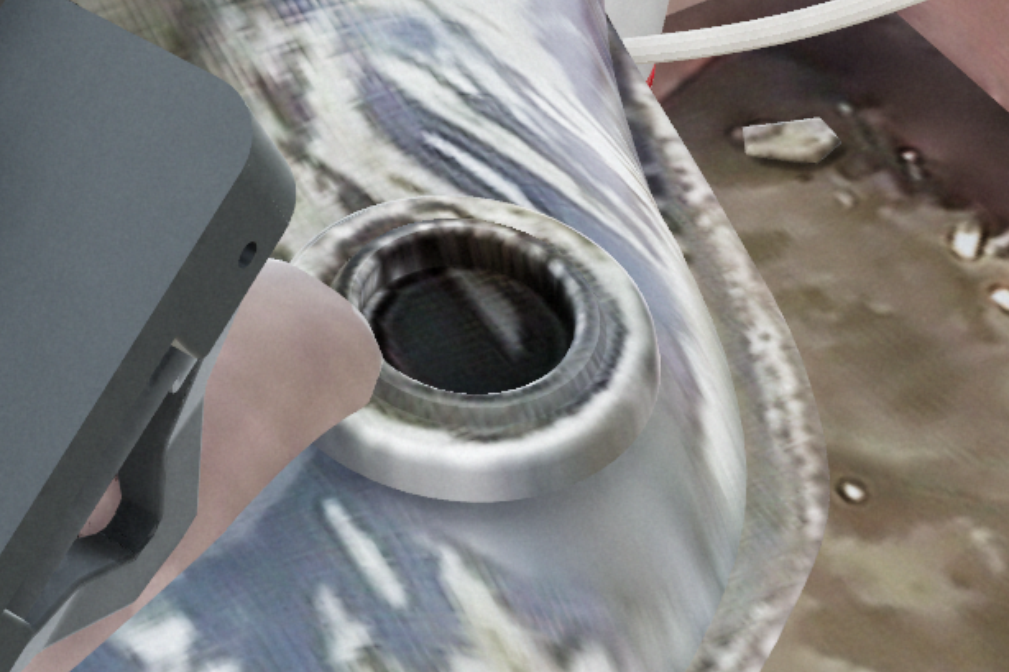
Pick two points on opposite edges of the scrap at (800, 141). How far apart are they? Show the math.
Real span ≈ 4.0 cm
Endpoints: (744, 141), (841, 141)
Span in pixels = 841 - 744 = 97 px
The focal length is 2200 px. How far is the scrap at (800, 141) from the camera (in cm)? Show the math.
Depth = focal length × real span / span in pixels = 2200 × 4.0 / 97 = 90.7 cm
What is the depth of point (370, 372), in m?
0.31
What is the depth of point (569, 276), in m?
0.36
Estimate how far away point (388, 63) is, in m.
0.40
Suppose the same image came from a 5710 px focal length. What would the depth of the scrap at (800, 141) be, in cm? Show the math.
Depth = focal length × real span / span in pixels = 5710 × 4.0 / 97 = 235.5 cm
